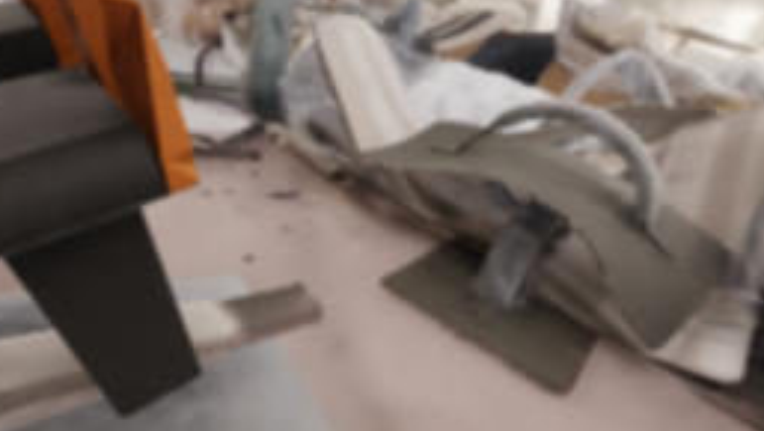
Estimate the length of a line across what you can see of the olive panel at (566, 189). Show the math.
True span ≈ 21.0 cm
Opposite edges: (465, 121), (713, 289)
Span in pixels = √((713 - 465)² + (289 - 121)²) = 300 px
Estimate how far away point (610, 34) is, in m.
0.578
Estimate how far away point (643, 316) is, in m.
0.249
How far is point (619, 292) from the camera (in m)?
0.247
